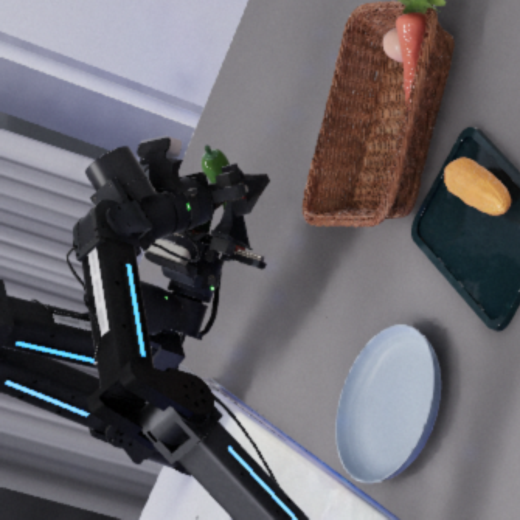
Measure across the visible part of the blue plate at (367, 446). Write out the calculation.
True size ≈ 19.7 cm
Edges: (362, 482), (414, 328)
Size in the image = √((414 − 362)² + (482 − 328)²) = 163 px
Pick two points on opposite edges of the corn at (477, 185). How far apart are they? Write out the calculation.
True size ≈ 4.7 cm
Edges: (466, 203), (488, 171)
Size in the image = √((488 − 466)² + (203 − 171)²) = 39 px
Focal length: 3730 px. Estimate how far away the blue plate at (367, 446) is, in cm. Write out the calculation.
Depth = focal length × true size ÷ size in the image = 3730 × 19.7 ÷ 163 = 450.8 cm
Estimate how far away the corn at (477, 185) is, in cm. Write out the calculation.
Depth = focal length × true size ÷ size in the image = 3730 × 4.7 ÷ 39 = 449.5 cm
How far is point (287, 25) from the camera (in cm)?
498.8
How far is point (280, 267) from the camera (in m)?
4.837
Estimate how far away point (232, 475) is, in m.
4.279
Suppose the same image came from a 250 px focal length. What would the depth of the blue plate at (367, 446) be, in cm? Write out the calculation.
Depth = focal length × true size ÷ size in the image = 250 × 19.7 ÷ 163 = 30.2 cm
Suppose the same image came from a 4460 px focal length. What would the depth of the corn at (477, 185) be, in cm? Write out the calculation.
Depth = focal length × true size ÷ size in the image = 4460 × 4.7 ÷ 39 = 537.5 cm
